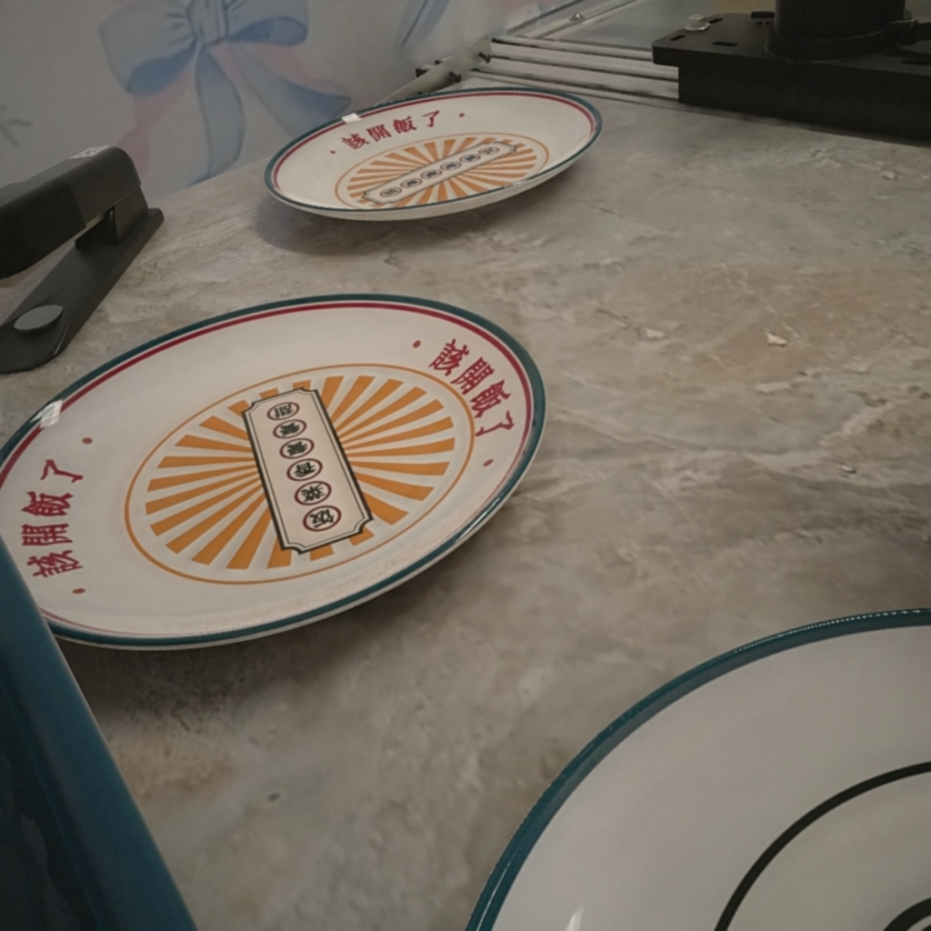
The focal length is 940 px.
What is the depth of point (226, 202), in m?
0.523
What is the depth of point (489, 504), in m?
0.246
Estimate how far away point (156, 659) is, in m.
0.249
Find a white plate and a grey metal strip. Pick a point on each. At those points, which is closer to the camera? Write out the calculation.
White plate: at (453, 169), depth ≈ 49.3 cm
Grey metal strip: at (426, 85), depth ≈ 64.7 cm
Depths: 49.3 < 64.7
Answer: white plate
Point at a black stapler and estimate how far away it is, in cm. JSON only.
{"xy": [26, 213], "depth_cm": 38.6}
